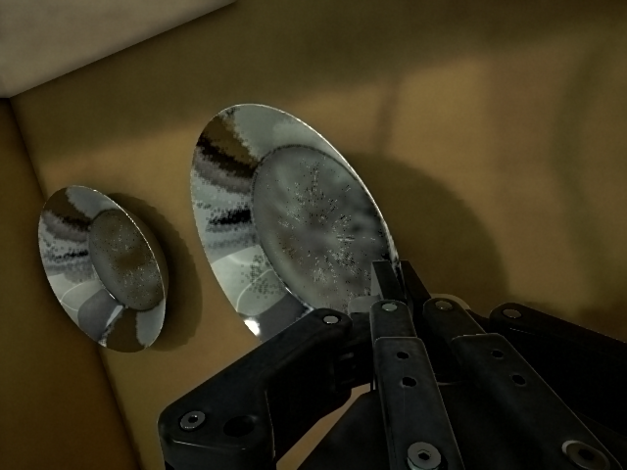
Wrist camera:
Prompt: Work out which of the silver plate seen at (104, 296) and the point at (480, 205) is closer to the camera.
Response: The point at (480, 205)

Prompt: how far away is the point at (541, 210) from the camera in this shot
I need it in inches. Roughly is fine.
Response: 7in

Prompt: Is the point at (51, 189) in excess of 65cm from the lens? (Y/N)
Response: N

